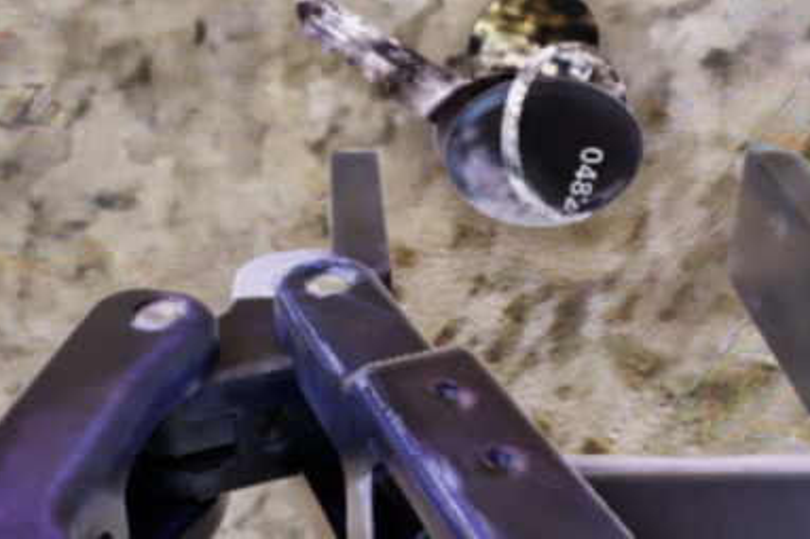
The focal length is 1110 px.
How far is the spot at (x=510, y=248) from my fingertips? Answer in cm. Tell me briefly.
My estimate: 3.2 cm.

